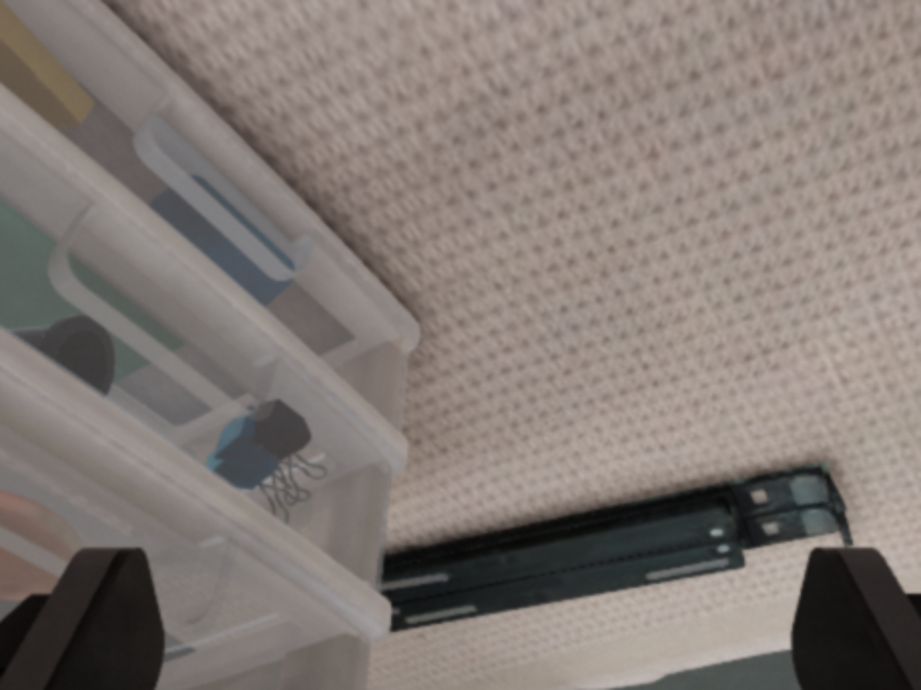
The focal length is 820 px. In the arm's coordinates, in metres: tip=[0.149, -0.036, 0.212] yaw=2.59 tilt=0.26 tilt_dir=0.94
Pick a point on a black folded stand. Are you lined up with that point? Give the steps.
Black folded stand: pixel (629, 540)
Where the gripper would land: (489, 7)
Offset right in the picture: about 0.077 m
Offset up in the picture: about -0.279 m
Picture right, in the arm's axes = (cos(yaw), sin(yaw)) = (cos(2.59), sin(2.59)) = (-0.852, 0.524)
Picture up, in the arm's axes = (-sin(yaw), cos(yaw)) = (-0.524, -0.852)
Move = offset right * picture right + offset up * picture up = 0.077 * (-0.852, 0.524) + (-0.279) * (-0.524, -0.852) = (0.081, 0.278) m
Goal = tip + move = (0.149, -0.036) + (0.081, 0.278) = (0.230, 0.242) m
Length of the move = sqrt(0.081^2 + 0.278^2) = 0.290 m
Lined up (within 0.02 m)? 0.290 >= 0.02, so no
